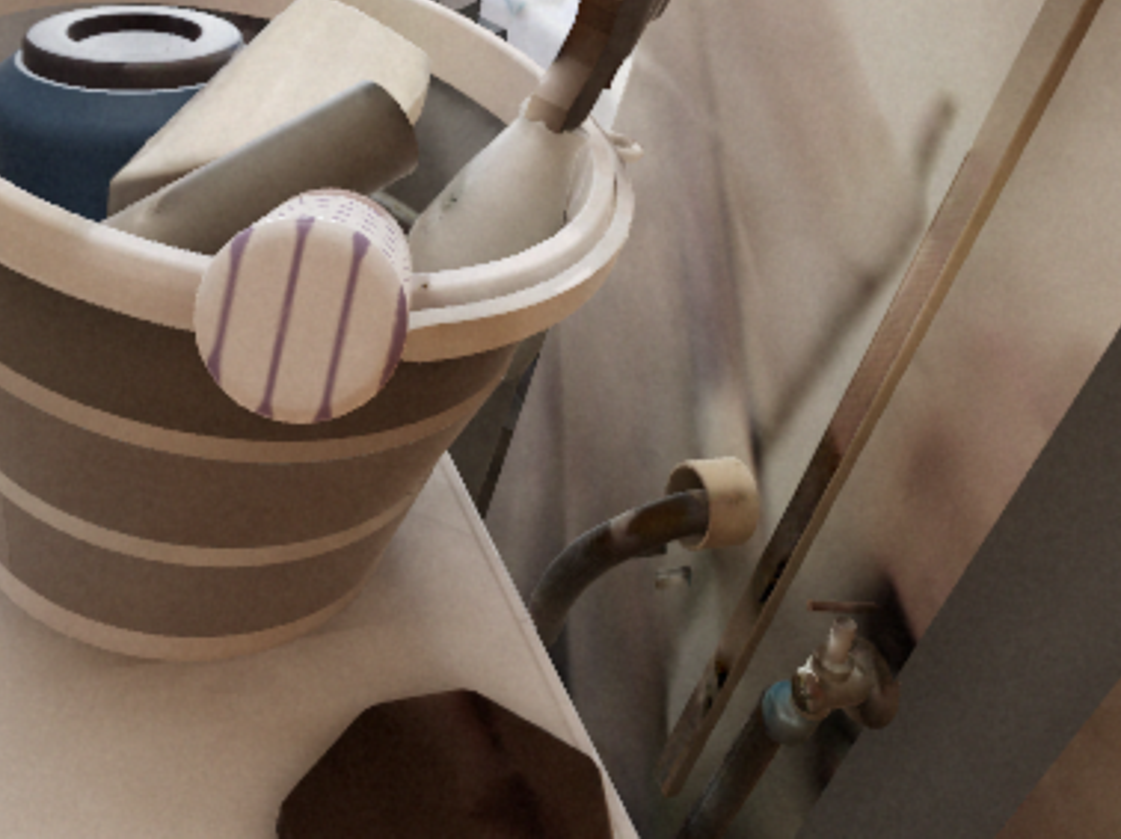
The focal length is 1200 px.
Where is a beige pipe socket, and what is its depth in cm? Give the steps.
Location: (736, 514)
Opposite edges: (707, 459), (718, 548)
Span in pixels = √((718 - 707)² + (548 - 459)²) = 90 px
True span ≈ 4.8 cm
Depth = focal length × true span / span in pixels = 1200 × 4.8 / 90 = 64.0 cm
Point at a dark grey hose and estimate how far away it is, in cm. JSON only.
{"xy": [645, 523], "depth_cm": 66.3}
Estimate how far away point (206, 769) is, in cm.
49.8
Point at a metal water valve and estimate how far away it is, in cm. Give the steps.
Location: (811, 701)
Opposite edges: (789, 746), (879, 652)
Span in pixels = √((879 - 789)² + (746 - 652)²) = 130 px
True span ≈ 6.7 cm
Depth = focal length × true span / span in pixels = 1200 × 6.7 / 130 = 61.8 cm
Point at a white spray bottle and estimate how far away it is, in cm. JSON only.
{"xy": [550, 140], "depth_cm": 51.9}
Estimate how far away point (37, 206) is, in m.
0.38
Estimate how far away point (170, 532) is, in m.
0.47
